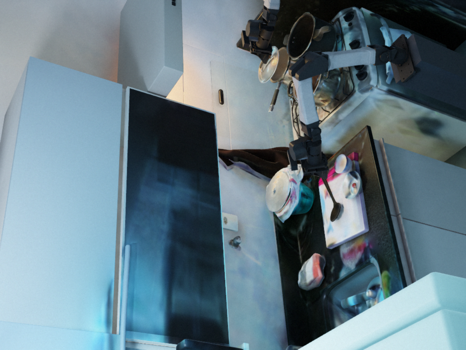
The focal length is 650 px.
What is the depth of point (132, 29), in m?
2.86
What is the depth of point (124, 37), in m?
2.95
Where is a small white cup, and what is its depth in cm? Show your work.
Pixel: (342, 165)
Endpoints: (343, 154), (343, 173)
Apparent span = 173 - 154 = 19 px
Physical span: about 7.9 cm
Depth = focal length * physical span / apparent span = 650 * 7.9 / 19 = 270.3 cm
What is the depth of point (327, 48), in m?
2.94
